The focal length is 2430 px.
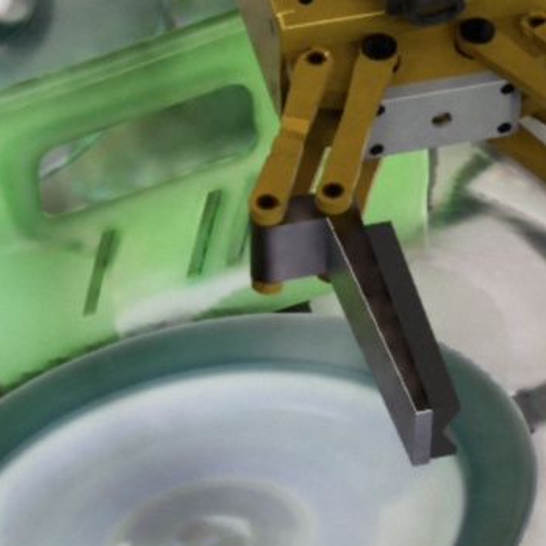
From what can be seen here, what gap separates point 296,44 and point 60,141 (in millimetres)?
284

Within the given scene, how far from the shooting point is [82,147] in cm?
109.9

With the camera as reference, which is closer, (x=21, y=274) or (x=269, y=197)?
(x=269, y=197)

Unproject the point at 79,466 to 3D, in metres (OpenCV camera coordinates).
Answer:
(-0.079, 0.079, 0.985)

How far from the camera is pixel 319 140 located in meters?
0.705

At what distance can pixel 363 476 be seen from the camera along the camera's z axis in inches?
37.29

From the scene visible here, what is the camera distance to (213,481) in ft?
3.155

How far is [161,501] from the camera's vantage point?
3.137ft

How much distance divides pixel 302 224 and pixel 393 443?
31.6cm

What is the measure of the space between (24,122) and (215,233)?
0.111m

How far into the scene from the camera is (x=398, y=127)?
0.697 m

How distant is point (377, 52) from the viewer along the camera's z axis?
69.3 centimetres

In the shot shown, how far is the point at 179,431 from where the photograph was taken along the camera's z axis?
0.995 m

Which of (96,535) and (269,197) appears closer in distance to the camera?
(269,197)

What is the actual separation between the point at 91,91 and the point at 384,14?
0.923ft

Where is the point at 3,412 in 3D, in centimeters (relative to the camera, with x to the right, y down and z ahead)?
(-11.0, 5.7, 99.6)

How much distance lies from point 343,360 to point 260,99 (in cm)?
11.2

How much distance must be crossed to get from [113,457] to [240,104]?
253mm

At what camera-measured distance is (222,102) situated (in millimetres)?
1179

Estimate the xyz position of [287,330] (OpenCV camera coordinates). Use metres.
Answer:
(0.006, 0.024, 1.005)
